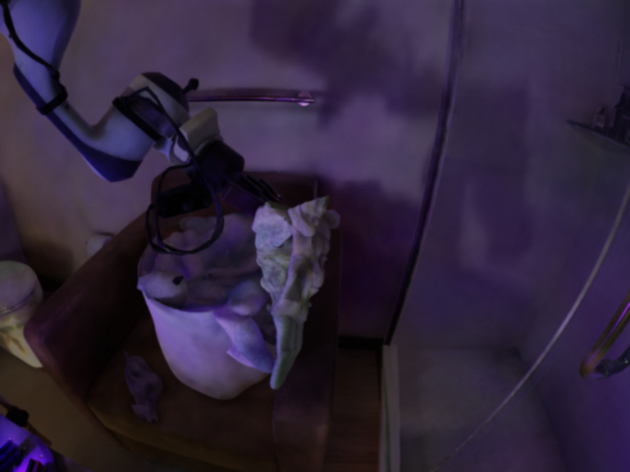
Please report the distance between the lens and the spot at pixel (222, 422). Tell me briefly.
The spot at pixel (222, 422) sits about 627 mm away.
Please report the distance between the lens and the light cloth @ (280, 258). Tell me briefly.
The light cloth @ (280, 258) sits about 470 mm away.
Please report the distance between the lens and the crumpled rag @ (152, 385). Tell me briefly.
The crumpled rag @ (152, 385) sits about 648 mm away.
Please report the distance between the lens and the spot at pixel (77, 213). Tell me briefly.
The spot at pixel (77, 213) sits about 1195 mm away.
Please report the distance between the lens and the towel rail @ (304, 97). Tell me briefly.
The towel rail @ (304, 97) sits about 838 mm away.
Please report the distance between the lens and the spot at pixel (116, 388). Tell me briefly.
The spot at pixel (116, 388) sits about 648 mm away.
How far apart, point to point, are the light cloth @ (280, 258) and the spot at pixel (69, 262)? Tell me briefly.
roughly 1630 mm
